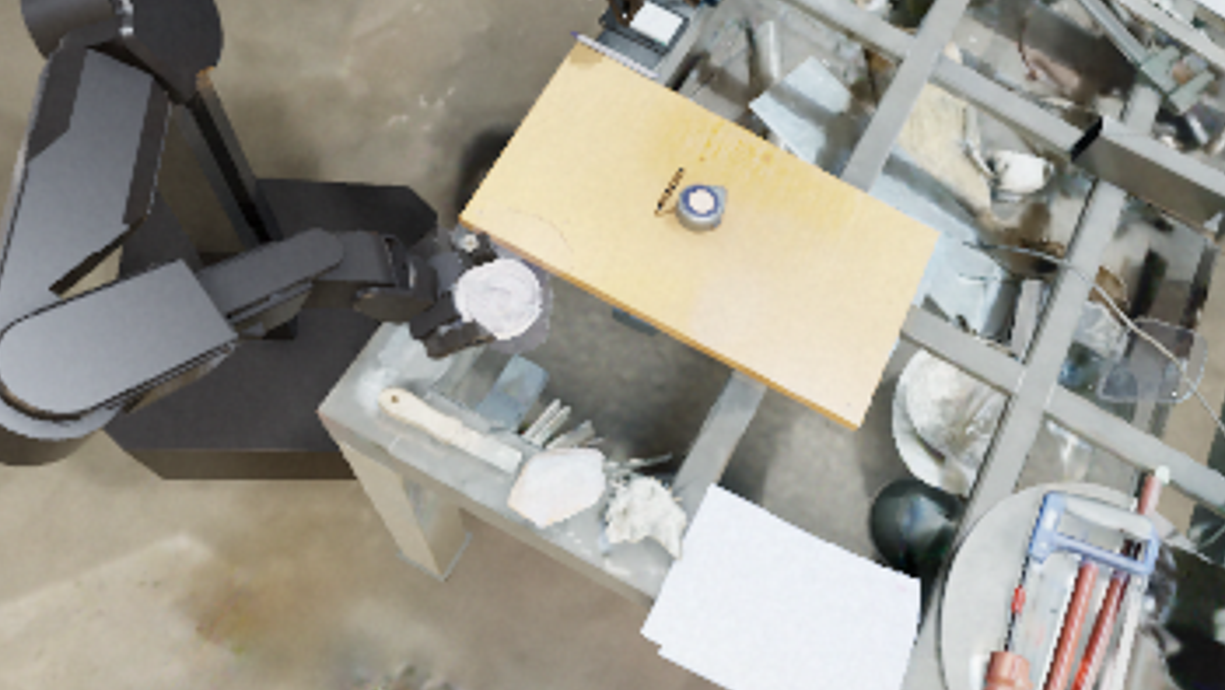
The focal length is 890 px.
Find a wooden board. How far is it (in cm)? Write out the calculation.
Pixel: (806, 285)
Edges: (518, 132), (899, 333)
Apparent size = sqrt((899 - 518)^2 + (333 - 132)^2) = 431 px
True size ≈ 58.7 cm
Depth = focal length * true size / apparent size = 890 * 58.7 / 431 = 121.2 cm
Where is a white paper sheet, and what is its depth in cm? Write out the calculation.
Pixel: (750, 586)
Edges: (673, 564), (905, 672)
Apparent size = sqrt((905 - 673)^2 + (672 - 564)^2) = 256 px
True size ≈ 31.2 cm
Depth = focal length * true size / apparent size = 890 * 31.2 / 256 = 108.5 cm
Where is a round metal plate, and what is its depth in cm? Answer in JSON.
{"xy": [985, 555], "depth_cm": 114.7}
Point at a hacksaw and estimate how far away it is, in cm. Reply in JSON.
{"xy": [1100, 513], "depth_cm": 116.4}
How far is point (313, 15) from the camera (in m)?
2.310
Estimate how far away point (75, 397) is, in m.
0.641
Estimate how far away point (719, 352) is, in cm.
115.3
